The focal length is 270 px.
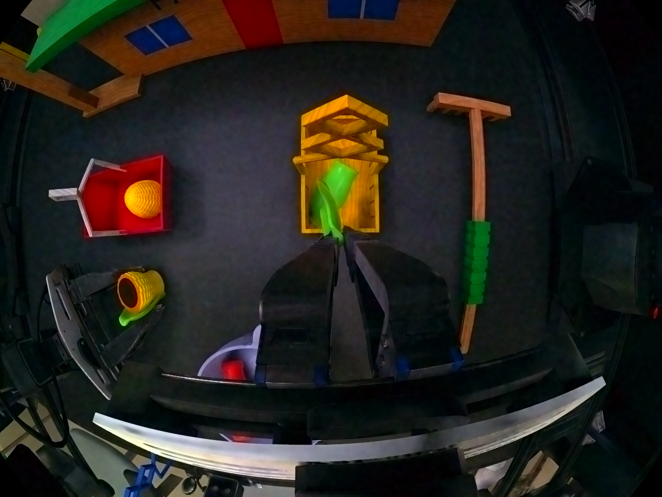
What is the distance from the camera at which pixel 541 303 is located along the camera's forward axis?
23.4cm

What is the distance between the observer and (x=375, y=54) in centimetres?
21.6

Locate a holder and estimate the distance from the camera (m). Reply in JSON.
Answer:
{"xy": [148, 484], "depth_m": 0.151}

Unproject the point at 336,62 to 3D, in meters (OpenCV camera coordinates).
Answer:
(0.005, -0.180, 0.217)

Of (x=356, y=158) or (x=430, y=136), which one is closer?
(x=356, y=158)

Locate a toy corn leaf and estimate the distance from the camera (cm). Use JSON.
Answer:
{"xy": [334, 222], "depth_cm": 13.6}

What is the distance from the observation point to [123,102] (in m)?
0.22

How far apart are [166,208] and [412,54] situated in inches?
11.01

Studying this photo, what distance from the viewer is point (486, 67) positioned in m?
0.21

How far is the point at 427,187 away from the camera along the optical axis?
22.6cm

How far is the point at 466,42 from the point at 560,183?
185 mm

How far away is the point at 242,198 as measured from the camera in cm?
22.9

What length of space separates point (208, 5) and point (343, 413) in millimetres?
272

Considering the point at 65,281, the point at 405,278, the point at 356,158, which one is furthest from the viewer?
the point at 65,281

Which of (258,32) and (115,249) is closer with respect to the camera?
(258,32)

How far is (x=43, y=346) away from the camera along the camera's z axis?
0.459 ft

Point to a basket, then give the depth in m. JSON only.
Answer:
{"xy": [350, 137], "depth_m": 0.111}

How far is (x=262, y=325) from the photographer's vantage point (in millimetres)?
75

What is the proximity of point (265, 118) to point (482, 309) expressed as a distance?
0.28 meters

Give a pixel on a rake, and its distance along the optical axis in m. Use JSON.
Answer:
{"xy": [475, 266], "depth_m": 0.208}

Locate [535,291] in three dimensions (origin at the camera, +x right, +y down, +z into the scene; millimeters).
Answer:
(225, 48, 233)
